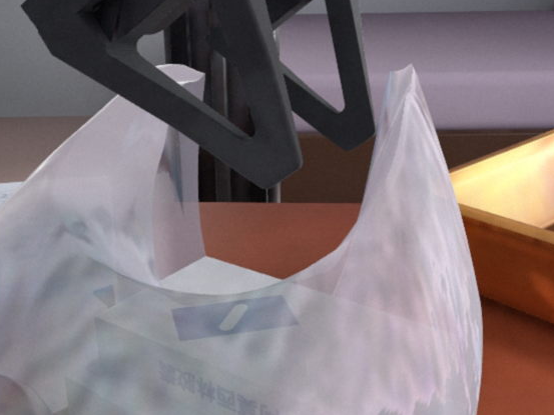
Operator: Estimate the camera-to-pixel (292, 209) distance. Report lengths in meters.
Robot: 0.476 m
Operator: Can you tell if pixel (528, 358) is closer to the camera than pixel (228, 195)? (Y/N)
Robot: Y
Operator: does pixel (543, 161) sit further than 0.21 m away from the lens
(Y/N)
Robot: Y
